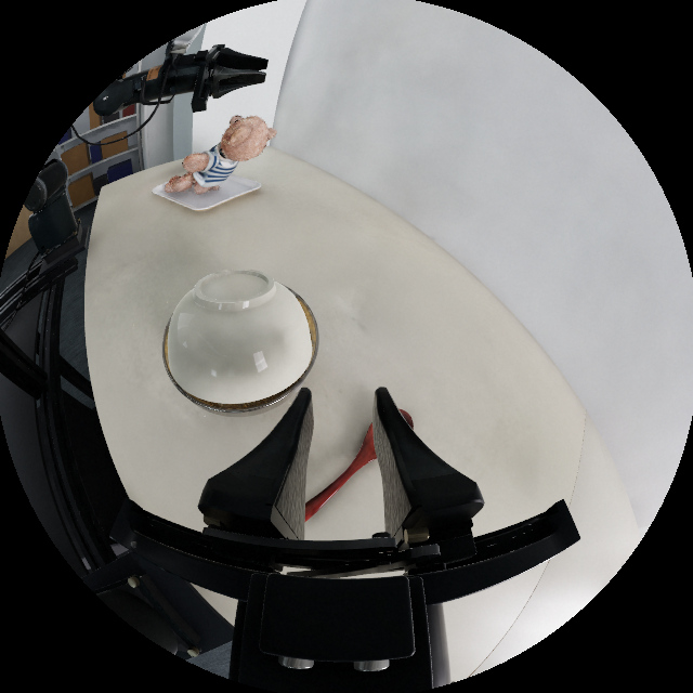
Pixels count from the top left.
Q1. Quick check: how far is the surface at [484, 519] from the white bowl at [234, 322]? Roughly is fine.
A1. 33 cm

Q2. Which would the camera see as farther away: the white bowl at [234, 322] or the red-brown spoon at [366, 452]?
A2. the red-brown spoon

Q3. Given 21 cm, is the brown teddy bear at [236, 141] nearer the camera than that?
A3. no

Q4. the camera and the surface at [289, 255] more than 20 cm apart?
A4. yes

Q5. How long would a straight line from the red-brown spoon at [366, 452] to the brown teddy bear at [236, 141] be? Roughly is fine.
A5. 53 cm

